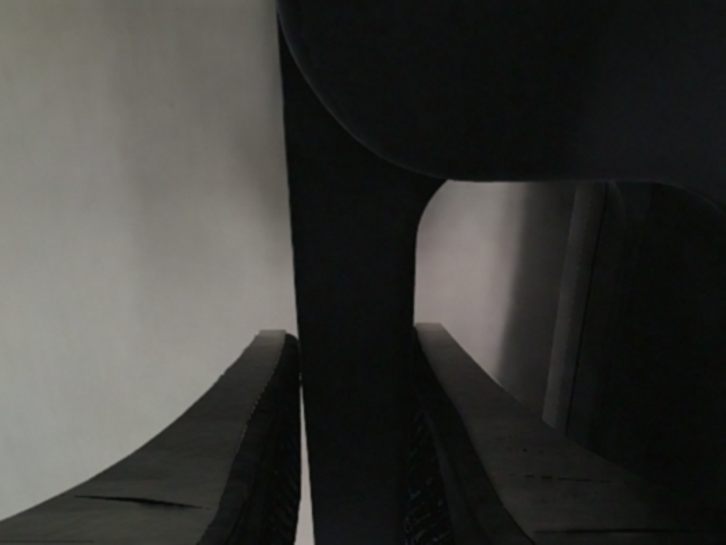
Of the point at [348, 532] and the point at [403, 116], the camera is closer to the point at [403, 116].
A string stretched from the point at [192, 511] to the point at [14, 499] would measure 6.0 inches.
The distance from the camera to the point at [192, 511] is 2.6 inches.
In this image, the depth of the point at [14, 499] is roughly 7.9 inches.
